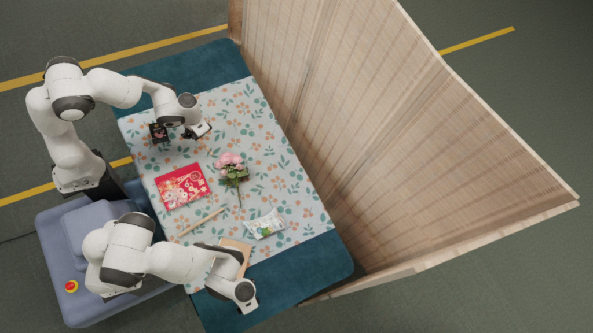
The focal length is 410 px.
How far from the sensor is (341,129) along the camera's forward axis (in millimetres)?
1885

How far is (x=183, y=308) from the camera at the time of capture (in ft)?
7.901

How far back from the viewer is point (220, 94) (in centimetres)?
211.3

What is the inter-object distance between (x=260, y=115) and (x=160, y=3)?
5.562 feet

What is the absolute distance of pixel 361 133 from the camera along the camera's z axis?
173.7 cm

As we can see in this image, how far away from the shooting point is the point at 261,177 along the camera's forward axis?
1982 mm

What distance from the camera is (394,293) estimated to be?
261.8cm

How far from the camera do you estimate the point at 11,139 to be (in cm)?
262.0

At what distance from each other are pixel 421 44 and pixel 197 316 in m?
1.976

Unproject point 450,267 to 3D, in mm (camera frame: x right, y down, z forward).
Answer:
(1027, 679, 2734)

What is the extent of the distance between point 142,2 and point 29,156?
141.4cm

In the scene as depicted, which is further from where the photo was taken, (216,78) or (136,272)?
(216,78)

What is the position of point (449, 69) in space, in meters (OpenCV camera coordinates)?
(0.429, -0.273, 1.146)

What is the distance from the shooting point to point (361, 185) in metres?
2.000

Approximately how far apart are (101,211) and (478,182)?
153.4 cm

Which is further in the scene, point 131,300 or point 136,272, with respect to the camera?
point 131,300

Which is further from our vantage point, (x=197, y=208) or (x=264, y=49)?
(x=264, y=49)

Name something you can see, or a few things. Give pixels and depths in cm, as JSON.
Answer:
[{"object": "red spiral-bound booklet", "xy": [185, 181], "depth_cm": 190.7}, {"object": "small black box", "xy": [161, 132], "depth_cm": 193.7}, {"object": "pink flower bouquet", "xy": [227, 158], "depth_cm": 190.8}, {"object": "white snack bag", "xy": [265, 223], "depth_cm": 186.9}]
